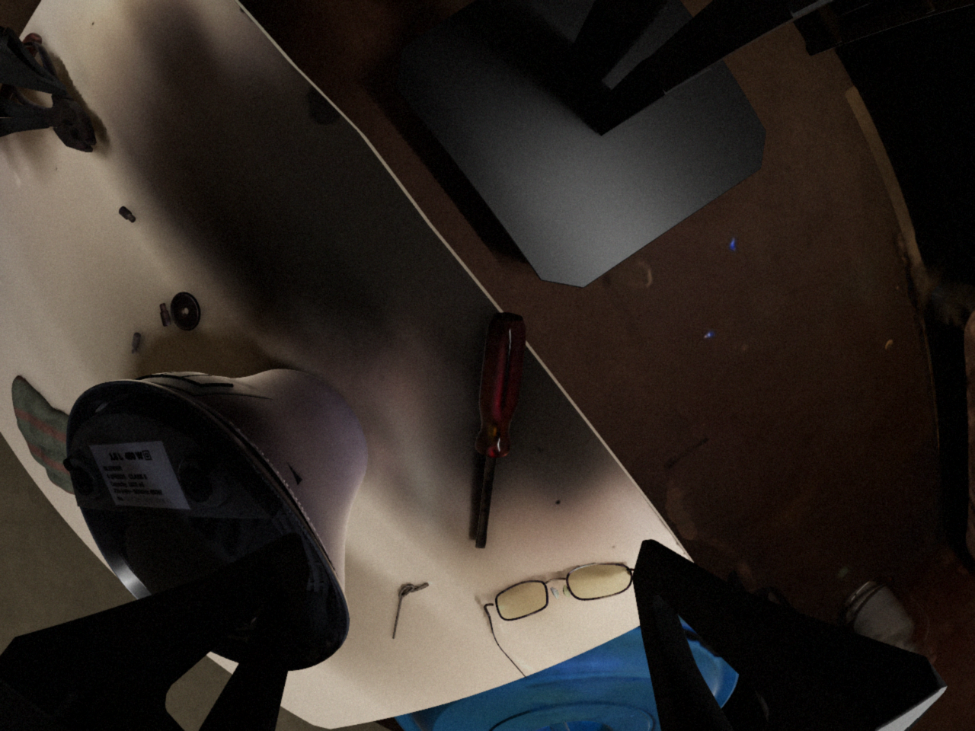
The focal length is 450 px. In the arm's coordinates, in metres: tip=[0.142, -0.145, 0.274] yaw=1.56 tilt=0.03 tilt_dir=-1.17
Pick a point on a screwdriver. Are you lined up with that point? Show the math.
Screwdriver: at (497, 339)
Where the gripper would land: (485, 343)
Gap right in the image ≈ 0.007 m
Gap up in the image ≈ 0.004 m
Image right, in the arm's axes = (cos(yaw), sin(yaw)) = (cos(1.56), sin(1.56)) = (0.011, 1.000)
Image up, in the arm's axes = (-sin(yaw), cos(yaw)) = (-1.000, 0.011)
Move = gap right × image right + gap up × image up = 0.007 × (0.011, 1.000) + 0.004 × (-1.000, 0.011) = (-0.004, 0.007) m
Goal = tip + move = (0.142, -0.145) + (-0.004, 0.007) = (0.138, -0.138) m
Distance to move = √((-0.004)² + 0.007²) = 0.008 m
Lined up (within 0.02 m)? 0.008 < 0.02, so yes
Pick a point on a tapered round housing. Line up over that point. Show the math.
Tapered round housing: at (294, 400)
Where the gripper would land: (485, 343)
Gap right in the image ≈ -0.114 m
Gap up in the image ≈ -0.027 m
Image right, in the arm's axes = (cos(yaw), sin(yaw)) = (cos(1.56), sin(1.56)) = (0.011, 1.000)
Image up, in the arm's axes = (-sin(yaw), cos(yaw)) = (-1.000, 0.011)
Move = gap right × image right + gap up × image up = -0.114 × (0.011, 1.000) + (-0.027) × (-1.000, 0.011) = (0.026, -0.114) m
Goal = tip + move = (0.142, -0.145) + (0.026, -0.114) = (0.168, -0.259) m
Distance to move = √(0.026² + (-0.114)²) = 0.117 m
Lined up before the move (within 0.02 m)? 0.117 ≥ 0.02, so no
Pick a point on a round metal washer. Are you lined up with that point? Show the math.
Round metal washer: at (182, 298)
Where the gripper would land: (485, 343)
Gap right in the image ≈ -0.233 m
Gap up in the image ≈ 0.026 m
Image right, in the arm's axes = (cos(yaw), sin(yaw)) = (cos(1.56), sin(1.56)) = (0.011, 1.000)
Image up, in the arm's axes = (-sin(yaw), cos(yaw)) = (-1.000, 0.011)
Move = gap right × image right + gap up × image up = -0.233 × (0.011, 1.000) + 0.026 × (-1.000, 0.011) = (-0.029, -0.233) m
Goal = tip + move = (0.142, -0.145) + (-0.029, -0.233) = (0.113, -0.378) m
Distance to move = √((-0.029)² + (-0.233)²) = 0.235 m
Lined up (within 0.02 m)? 0.235 ≥ 0.02, so no
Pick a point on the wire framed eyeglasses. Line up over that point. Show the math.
Wire framed eyeglasses: at (587, 578)
Where the gripper would land: (485, 343)
Gap right in the image ≈ 0.093 m
Gap up in the image ≈ -0.212 m
Image right, in the arm's axes = (cos(yaw), sin(yaw)) = (cos(1.56), sin(1.56)) = (0.011, 1.000)
Image up, in the arm's axes = (-sin(yaw), cos(yaw)) = (-1.000, 0.011)
Move = gap right × image right + gap up × image up = 0.093 × (0.011, 1.000) + (-0.212) × (-1.000, 0.011) = (0.213, 0.091) m
Goal = tip + move = (0.142, -0.145) + (0.213, 0.091) = (0.355, -0.054) m
Distance to move = √(0.213² + 0.091²) = 0.232 m
Lined up before the move (within 0.02 m)? 0.232 ≥ 0.02, so no
